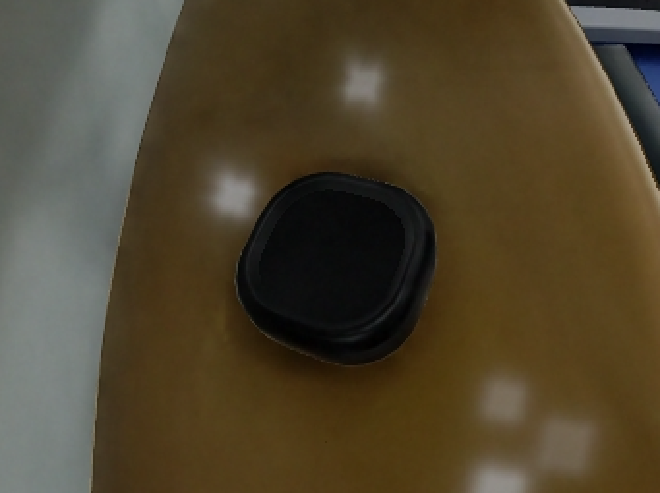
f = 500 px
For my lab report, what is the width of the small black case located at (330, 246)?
54 mm

